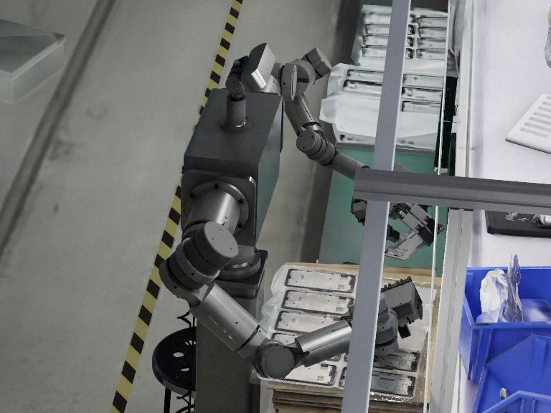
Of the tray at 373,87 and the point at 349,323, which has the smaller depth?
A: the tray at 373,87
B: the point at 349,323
B
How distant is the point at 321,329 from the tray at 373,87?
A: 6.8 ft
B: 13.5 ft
A
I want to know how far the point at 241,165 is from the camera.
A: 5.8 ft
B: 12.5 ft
B
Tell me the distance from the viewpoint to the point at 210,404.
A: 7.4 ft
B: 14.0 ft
B
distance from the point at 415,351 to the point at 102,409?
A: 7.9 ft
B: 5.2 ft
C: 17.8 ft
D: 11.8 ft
B
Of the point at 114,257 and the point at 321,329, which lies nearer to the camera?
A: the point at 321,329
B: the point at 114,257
A
